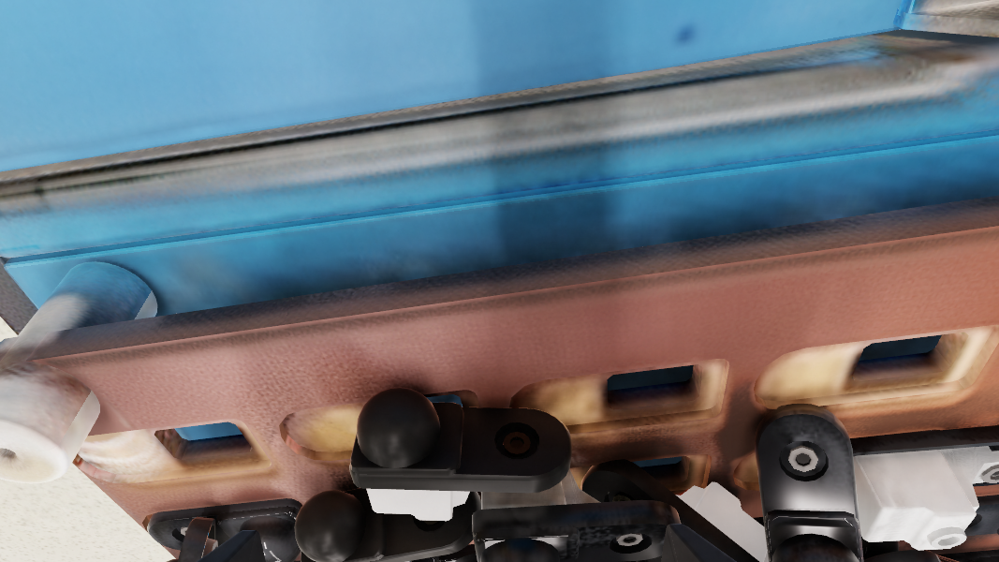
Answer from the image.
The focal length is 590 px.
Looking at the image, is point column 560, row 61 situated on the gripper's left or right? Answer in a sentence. I'd say right.
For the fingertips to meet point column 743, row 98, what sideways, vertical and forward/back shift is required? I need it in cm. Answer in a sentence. Move the gripper 6.7 cm to the right, 7.3 cm up and 7.3 cm forward.
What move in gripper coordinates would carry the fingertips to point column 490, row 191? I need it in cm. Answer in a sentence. In the gripper's own frame, the offset from the fingertips to point column 490, row 191 is 0.7 cm to the right, 5.0 cm up and 8.0 cm forward.
